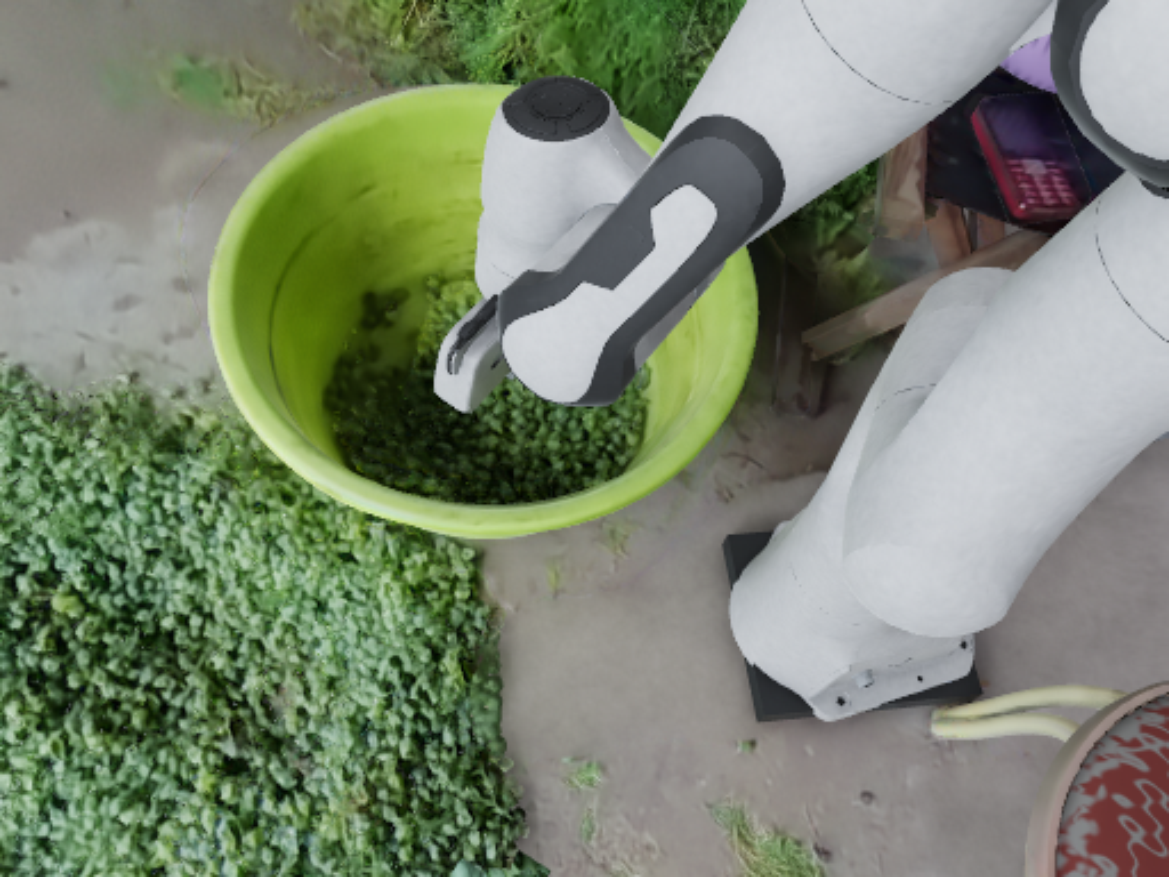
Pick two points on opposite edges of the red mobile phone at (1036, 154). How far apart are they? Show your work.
Real size ≈ 6.6 cm
Edge pixels: (991, 171), (1070, 142)
Apparent size = √((1070 - 991)² + (171 - 142)²) = 84 px
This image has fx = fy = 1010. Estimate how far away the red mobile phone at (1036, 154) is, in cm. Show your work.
Depth = focal length × real size / apparent size = 1010 × 6.6 / 84 = 79.4 cm
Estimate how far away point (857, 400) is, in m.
1.068
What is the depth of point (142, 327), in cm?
102.8
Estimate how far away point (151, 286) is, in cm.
105.3
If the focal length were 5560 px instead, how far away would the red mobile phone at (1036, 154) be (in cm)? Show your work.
Depth = focal length × real size / apparent size = 5560 × 6.6 / 84 = 436.9 cm
